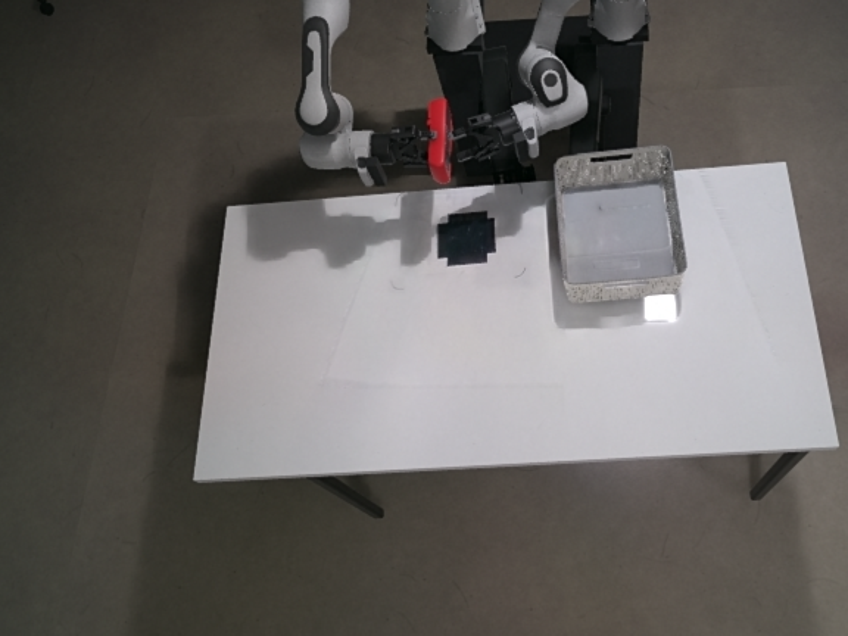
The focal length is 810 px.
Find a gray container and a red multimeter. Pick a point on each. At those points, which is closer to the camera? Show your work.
Gray container: pixel (639, 223), depth ~ 209.5 cm
Red multimeter: pixel (439, 152), depth ~ 188.0 cm
Compare the depths: 188.0 < 209.5
Closer to the camera: red multimeter
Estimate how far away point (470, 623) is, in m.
2.48
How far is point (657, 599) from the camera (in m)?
2.45
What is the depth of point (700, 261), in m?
2.04
